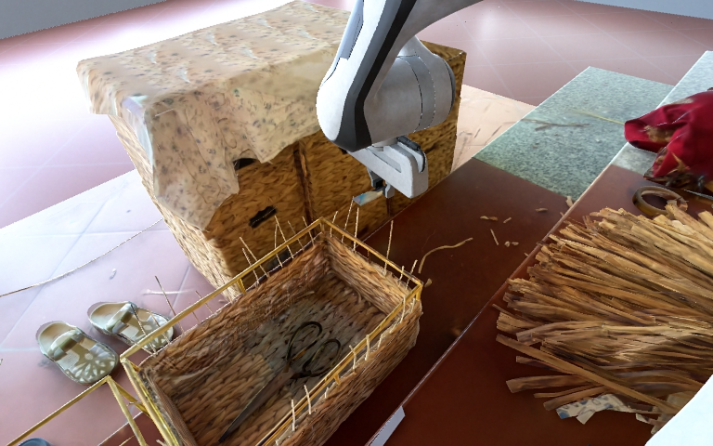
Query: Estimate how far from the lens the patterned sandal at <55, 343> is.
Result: 84.2 centimetres
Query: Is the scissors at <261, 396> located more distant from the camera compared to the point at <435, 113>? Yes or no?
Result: yes
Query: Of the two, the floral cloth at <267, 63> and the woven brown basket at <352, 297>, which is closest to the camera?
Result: the floral cloth
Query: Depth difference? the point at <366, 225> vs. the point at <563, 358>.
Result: 58.9 centimetres
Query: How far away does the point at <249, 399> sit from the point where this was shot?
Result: 65.2 centimetres
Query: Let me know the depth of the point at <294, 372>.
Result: 66.0 centimetres
